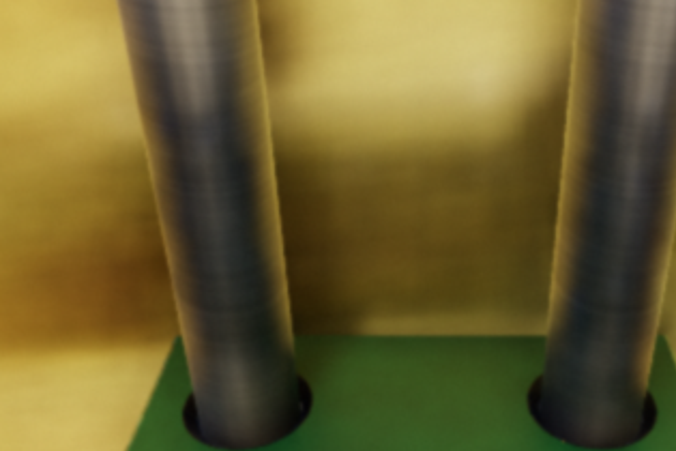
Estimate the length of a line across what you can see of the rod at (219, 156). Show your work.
Real size ≈ 1.4 cm
Edges: (150, 170), (272, 147)
Size in pixels = sqrt((272 - 150)^2 + (170 - 147)^2) = 124 px
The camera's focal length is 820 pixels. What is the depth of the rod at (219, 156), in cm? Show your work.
Depth = focal length * real size / size in pixels = 820 * 1.4 / 124 = 9.3 cm
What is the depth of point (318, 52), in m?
0.11
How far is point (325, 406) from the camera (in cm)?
11.4
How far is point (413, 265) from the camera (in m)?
0.12
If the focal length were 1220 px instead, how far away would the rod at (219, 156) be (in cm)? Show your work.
Depth = focal length * real size / size in pixels = 1220 * 1.4 / 124 = 13.8 cm
